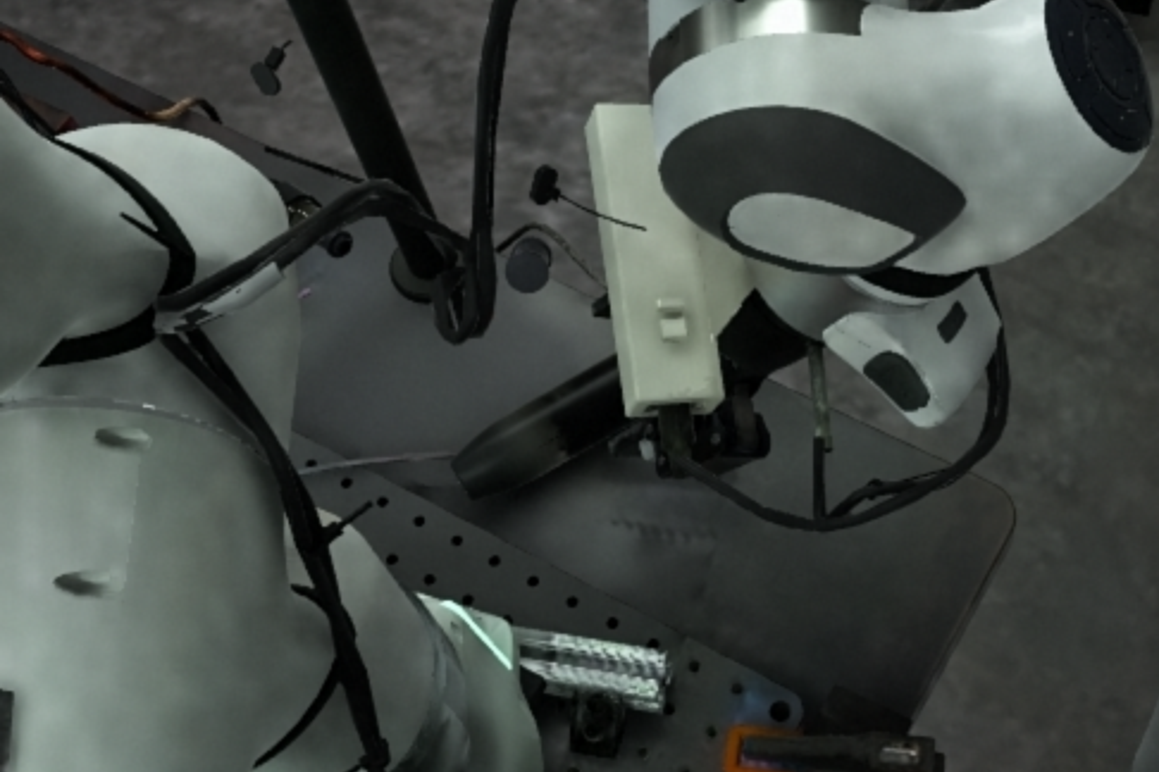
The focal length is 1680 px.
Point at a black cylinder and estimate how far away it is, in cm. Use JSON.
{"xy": [480, 463], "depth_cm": 91.1}
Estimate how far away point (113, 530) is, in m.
0.470
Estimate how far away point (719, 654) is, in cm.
86.4
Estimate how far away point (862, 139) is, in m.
0.561
